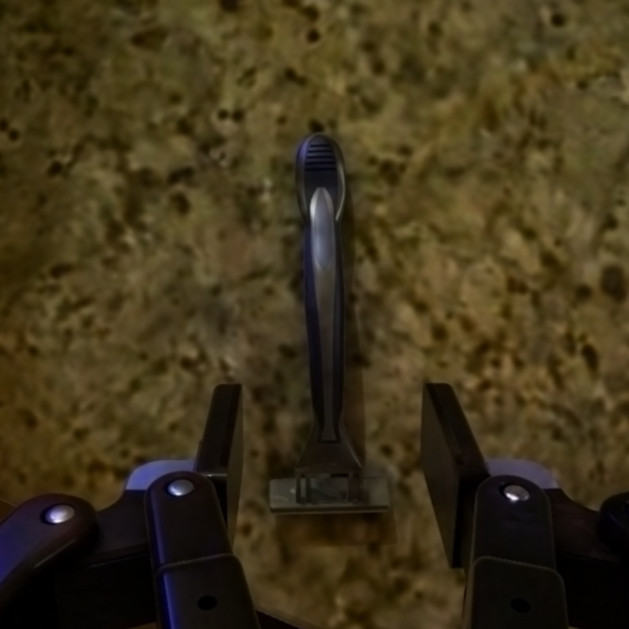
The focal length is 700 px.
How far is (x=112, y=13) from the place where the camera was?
9.56 inches

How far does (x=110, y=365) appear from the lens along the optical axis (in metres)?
0.238

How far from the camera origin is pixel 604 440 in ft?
0.788

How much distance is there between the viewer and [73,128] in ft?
0.791

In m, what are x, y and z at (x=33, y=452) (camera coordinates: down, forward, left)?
(0.047, 0.237, 0.096)

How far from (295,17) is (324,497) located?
16.5 centimetres

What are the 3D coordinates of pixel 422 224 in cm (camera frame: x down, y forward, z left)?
(-3.1, 24.2, -3.7)

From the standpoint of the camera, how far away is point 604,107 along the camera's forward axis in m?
0.245

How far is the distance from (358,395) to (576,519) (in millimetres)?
124

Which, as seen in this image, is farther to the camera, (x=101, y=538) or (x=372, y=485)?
(x=372, y=485)

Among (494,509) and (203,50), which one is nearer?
(494,509)

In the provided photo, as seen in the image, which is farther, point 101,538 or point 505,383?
point 505,383

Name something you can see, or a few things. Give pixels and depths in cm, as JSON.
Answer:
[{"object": "razor", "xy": [330, 493], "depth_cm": 23.1}]

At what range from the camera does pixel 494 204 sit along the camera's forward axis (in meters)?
0.243

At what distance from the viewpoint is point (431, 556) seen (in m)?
0.238

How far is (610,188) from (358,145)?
3.48 inches

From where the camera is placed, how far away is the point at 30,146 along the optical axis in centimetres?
24.0
